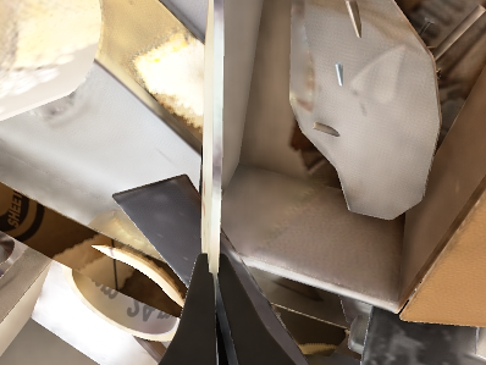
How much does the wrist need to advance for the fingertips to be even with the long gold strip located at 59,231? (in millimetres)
124 millimetres
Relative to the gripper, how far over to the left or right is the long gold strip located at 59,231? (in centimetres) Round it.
Left by 9 centimetres
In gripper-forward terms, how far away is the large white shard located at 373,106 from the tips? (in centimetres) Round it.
7 centimetres
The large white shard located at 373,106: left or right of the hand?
Right
